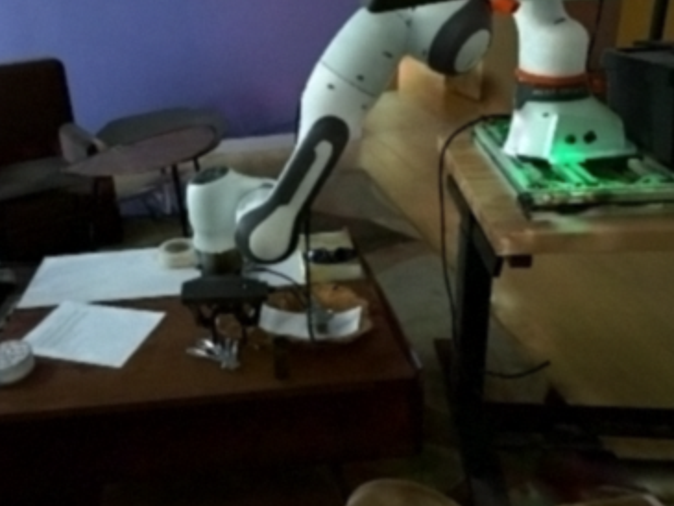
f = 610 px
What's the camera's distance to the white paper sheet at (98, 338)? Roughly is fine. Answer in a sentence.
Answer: Relative to the camera, the white paper sheet at (98, 338) sits at a depth of 1.3 m.
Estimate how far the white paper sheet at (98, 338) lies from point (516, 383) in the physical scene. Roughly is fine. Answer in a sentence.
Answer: The white paper sheet at (98, 338) lies at a distance from point (516, 383) of about 1.2 m.
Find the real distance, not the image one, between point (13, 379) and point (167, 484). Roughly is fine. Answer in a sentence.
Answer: Taking depth into account, point (13, 379) and point (167, 484) are 0.5 m apart.
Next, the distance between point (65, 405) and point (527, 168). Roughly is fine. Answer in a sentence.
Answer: Point (527, 168) lies at a distance from point (65, 405) of about 0.9 m.
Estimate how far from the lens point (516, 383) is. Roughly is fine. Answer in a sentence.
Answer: As far as I can tell, point (516, 383) is 1.8 m from the camera.
